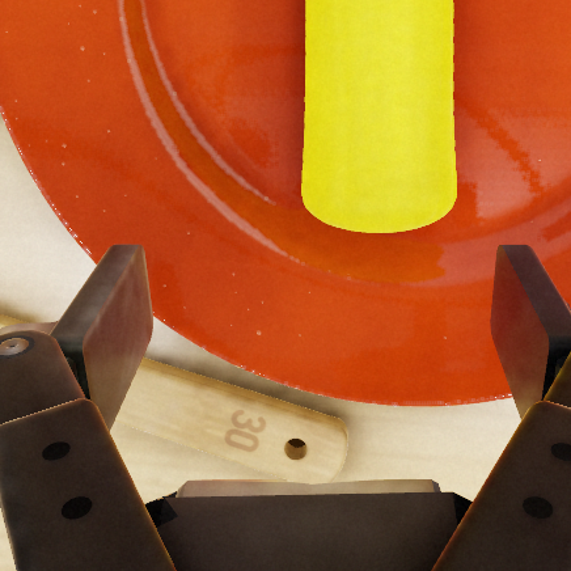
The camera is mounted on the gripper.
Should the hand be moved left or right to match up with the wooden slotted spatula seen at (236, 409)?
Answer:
left
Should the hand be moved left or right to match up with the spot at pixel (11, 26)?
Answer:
left
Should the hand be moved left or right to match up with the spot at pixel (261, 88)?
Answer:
left
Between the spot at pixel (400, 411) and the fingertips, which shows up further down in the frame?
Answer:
the spot at pixel (400, 411)
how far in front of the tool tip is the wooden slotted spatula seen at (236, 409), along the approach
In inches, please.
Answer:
about 2.1 in
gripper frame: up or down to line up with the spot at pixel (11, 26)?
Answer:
up
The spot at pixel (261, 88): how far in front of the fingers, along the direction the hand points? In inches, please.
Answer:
about 3.3 in
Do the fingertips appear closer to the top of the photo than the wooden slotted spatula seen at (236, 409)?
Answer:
yes
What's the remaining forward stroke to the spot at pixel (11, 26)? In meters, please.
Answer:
about 0.071 m
